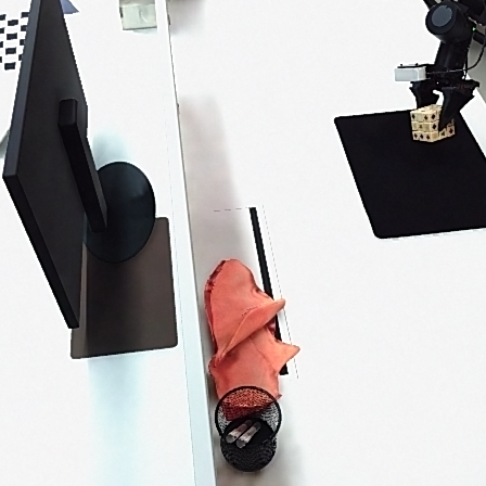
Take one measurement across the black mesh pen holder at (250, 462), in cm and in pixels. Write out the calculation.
Actual size ≈ 8.2 cm
Edges: (216, 429), (278, 429)
Size in pixels = 278 - 216 = 62 px
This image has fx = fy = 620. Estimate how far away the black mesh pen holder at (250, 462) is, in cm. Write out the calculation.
Depth = focal length · actual size / size in pixels = 620 · 8.2 / 62 = 82.0 cm
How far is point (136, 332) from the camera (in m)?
1.036
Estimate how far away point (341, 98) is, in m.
1.425
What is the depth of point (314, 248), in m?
1.146
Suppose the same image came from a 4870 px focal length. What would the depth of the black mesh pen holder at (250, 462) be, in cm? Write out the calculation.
Depth = focal length · actual size / size in pixels = 4870 · 8.2 / 62 = 644.1 cm
